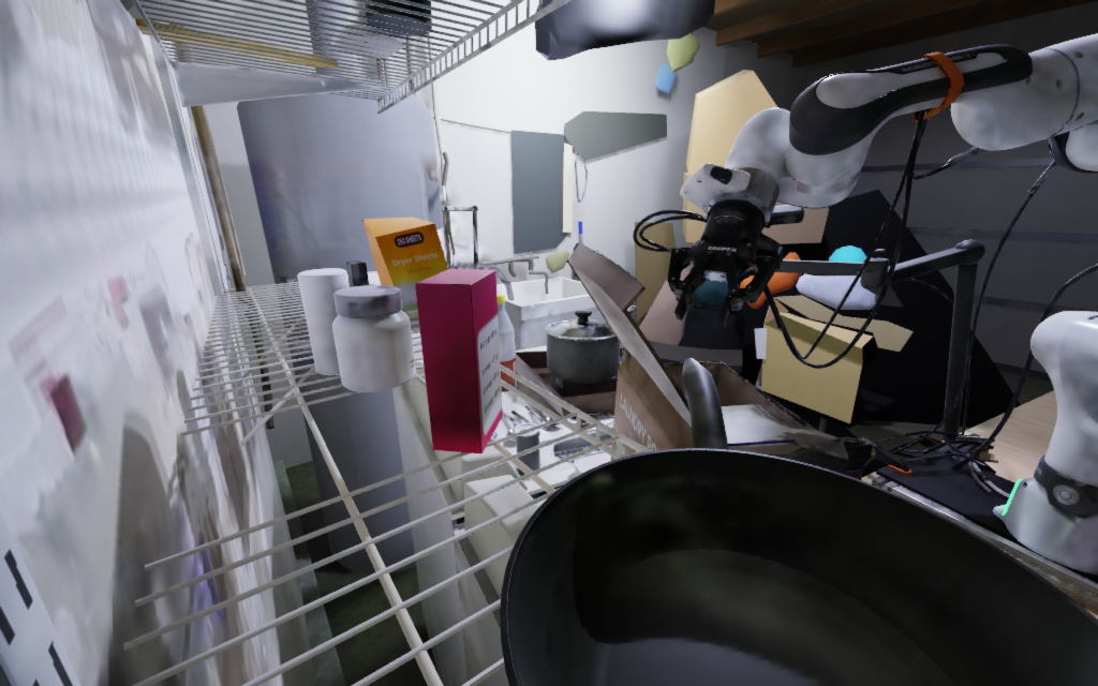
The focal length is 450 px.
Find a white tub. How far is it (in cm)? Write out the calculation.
Position in the image: (364, 362)
Edge pixels: (370, 318), (378, 390)
Apparent size = sqrt((378 - 370)**2 + (390 - 318)**2) = 72 px
Real size ~ 7.4 cm
Depth = focal length * real size / apparent size = 450 * 7.4 / 72 = 46.2 cm
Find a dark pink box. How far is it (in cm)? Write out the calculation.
Position in the image: (450, 377)
Edge pixels: (455, 269), (464, 452)
Apparent size = sqrt((464 - 455)**2 + (452 - 269)**2) = 183 px
Real size ~ 14.0 cm
Depth = focal length * real size / apparent size = 450 * 14.0 / 183 = 34.4 cm
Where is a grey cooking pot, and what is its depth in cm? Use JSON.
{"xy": [604, 358], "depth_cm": 108.1}
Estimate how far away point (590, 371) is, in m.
1.080
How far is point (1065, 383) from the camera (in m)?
0.710
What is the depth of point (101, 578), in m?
0.194
